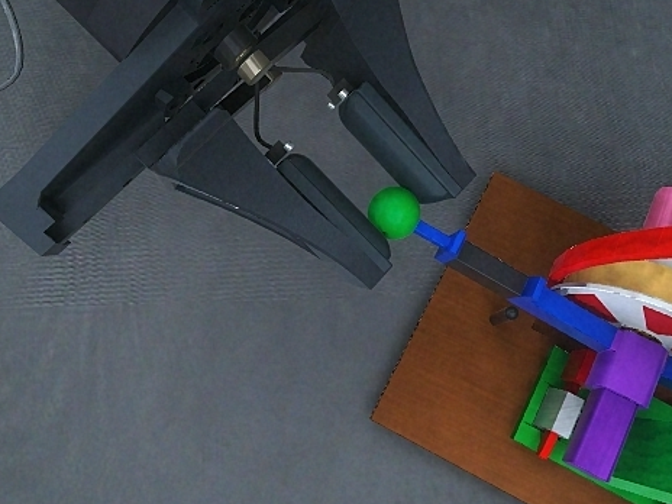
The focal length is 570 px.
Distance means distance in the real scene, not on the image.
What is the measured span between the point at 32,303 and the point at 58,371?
3.4 cm

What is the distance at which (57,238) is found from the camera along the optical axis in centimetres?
16.3

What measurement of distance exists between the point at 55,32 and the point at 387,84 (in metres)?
0.214

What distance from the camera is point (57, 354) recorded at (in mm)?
267

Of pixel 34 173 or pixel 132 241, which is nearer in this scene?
pixel 34 173

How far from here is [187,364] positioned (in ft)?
0.871

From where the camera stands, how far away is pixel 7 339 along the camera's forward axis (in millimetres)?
269

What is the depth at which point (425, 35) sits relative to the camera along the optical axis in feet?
0.986

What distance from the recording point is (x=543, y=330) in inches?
10.29

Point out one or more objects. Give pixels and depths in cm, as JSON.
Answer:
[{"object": "axle", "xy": [606, 407], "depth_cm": 18.7}]

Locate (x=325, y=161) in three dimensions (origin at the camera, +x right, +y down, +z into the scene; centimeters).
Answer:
(-0.5, -4.6, 28.6)

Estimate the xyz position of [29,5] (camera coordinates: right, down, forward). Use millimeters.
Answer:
(-158, -128, 306)

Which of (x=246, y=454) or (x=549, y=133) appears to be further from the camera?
(x=549, y=133)

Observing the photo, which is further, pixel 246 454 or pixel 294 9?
pixel 246 454

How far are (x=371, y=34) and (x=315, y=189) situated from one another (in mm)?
49

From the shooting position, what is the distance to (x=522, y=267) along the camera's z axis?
265mm

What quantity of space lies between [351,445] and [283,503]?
0.038 metres

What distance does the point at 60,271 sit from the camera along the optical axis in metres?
0.276
